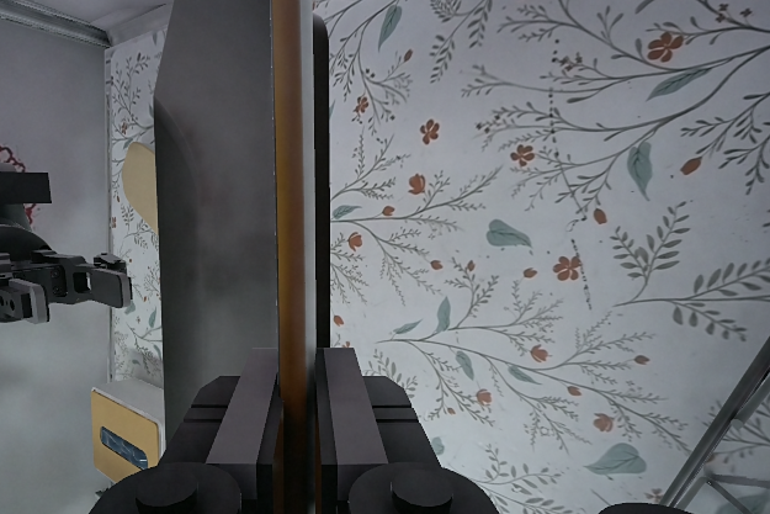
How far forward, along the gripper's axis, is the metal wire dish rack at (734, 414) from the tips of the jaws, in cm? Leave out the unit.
9
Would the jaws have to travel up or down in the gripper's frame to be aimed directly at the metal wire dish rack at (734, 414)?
down
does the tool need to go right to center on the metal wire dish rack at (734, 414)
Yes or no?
yes
